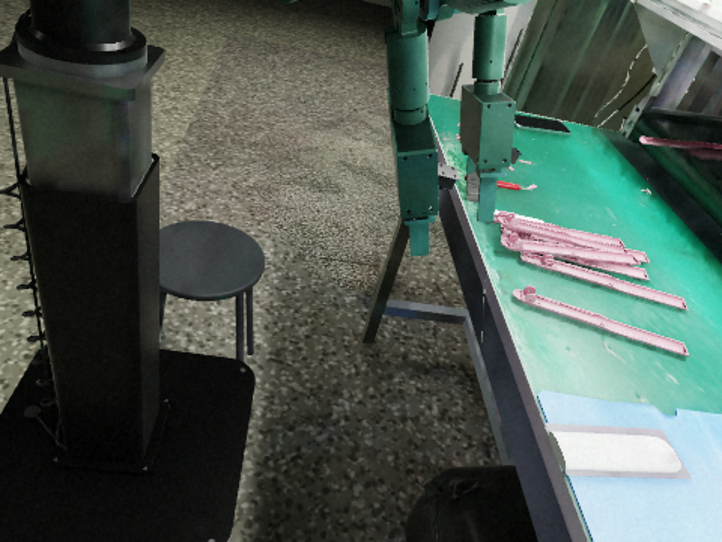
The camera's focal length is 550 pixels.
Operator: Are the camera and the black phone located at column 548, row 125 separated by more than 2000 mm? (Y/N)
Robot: N
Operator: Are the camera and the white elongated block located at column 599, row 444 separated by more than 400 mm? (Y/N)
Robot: Y
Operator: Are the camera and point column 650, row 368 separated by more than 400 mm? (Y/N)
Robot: Y
